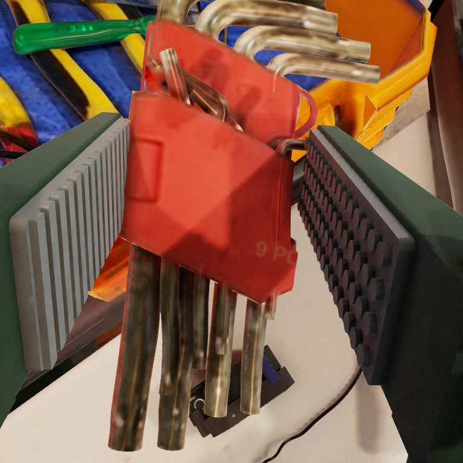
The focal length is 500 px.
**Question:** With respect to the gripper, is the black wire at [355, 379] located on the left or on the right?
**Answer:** right

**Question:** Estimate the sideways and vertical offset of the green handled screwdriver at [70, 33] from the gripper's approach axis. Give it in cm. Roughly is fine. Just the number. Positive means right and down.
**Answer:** -7, -3

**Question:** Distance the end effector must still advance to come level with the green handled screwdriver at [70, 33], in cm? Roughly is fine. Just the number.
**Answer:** 13

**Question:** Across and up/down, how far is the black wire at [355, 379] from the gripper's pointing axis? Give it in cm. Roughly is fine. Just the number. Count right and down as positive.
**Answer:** 6, 12

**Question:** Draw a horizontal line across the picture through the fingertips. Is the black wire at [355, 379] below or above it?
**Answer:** below

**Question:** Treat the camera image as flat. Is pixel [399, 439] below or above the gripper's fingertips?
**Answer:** below

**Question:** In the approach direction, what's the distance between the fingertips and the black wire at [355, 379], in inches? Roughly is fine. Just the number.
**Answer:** 3

